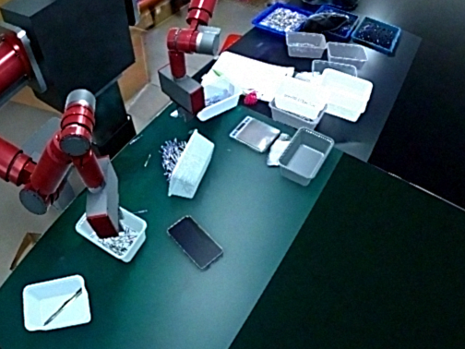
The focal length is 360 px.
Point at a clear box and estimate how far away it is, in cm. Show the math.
Pixel: (308, 151)
Edges: (287, 145), (320, 165)
Apparent size = sqrt((320 - 287)^2 + (165 - 145)^2) = 39 px
Real size: about 11.5 cm
Depth = focal length * real size / apparent size = 360 * 11.5 / 39 = 106.2 cm
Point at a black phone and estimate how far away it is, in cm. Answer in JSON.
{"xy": [200, 247], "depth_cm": 87.8}
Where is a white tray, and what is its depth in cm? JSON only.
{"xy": [216, 86], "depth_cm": 120.5}
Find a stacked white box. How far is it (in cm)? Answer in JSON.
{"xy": [306, 90], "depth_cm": 115.8}
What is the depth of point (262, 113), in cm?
120.7
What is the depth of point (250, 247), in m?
0.901
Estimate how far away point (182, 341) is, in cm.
74.2
